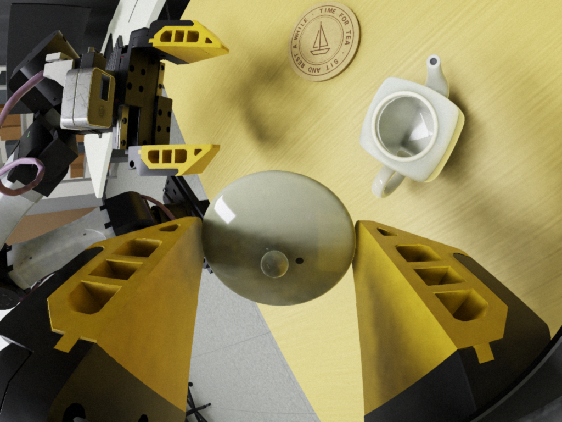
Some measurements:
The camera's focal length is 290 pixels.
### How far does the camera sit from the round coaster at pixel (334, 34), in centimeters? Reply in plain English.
The camera is 25.5 cm from the round coaster at pixel (334, 34).

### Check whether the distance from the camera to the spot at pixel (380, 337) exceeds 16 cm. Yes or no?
no

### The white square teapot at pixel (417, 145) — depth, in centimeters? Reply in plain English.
Somewhere near 21.9 cm.

